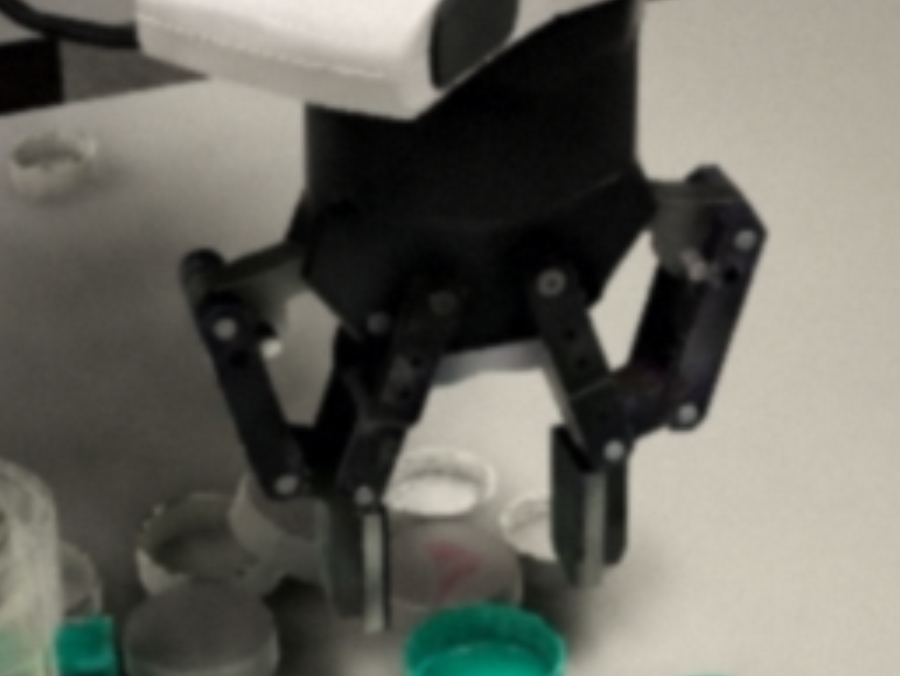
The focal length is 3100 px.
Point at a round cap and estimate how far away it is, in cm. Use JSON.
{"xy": [68, 173], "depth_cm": 100.9}
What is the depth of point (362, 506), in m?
0.74
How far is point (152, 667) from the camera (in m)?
0.79
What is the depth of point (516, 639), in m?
0.80
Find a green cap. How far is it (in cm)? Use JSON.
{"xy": [471, 656], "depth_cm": 80.1}
